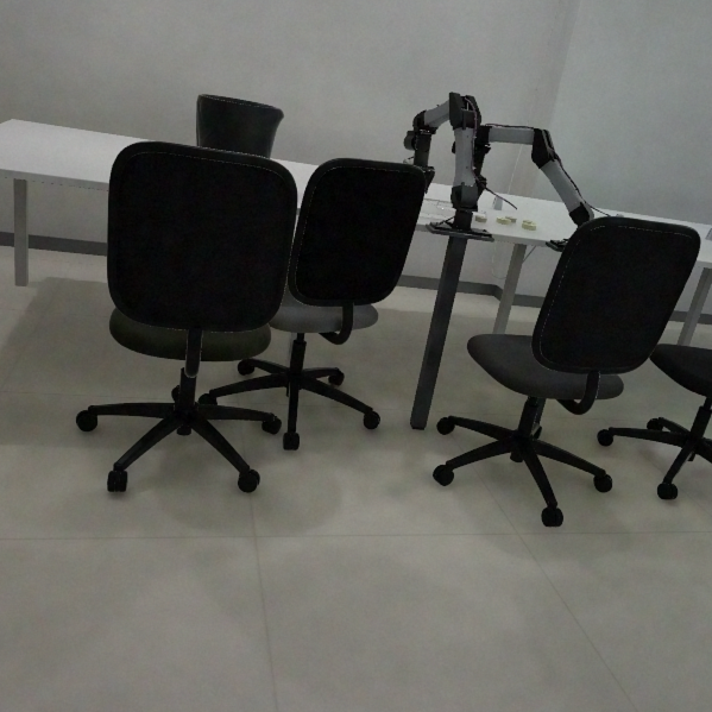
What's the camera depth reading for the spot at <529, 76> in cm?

414 cm.

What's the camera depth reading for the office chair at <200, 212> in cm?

169 cm.

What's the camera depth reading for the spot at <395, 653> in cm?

158 cm.

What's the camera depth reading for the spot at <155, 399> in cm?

252 cm.

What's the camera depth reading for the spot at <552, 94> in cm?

410 cm.

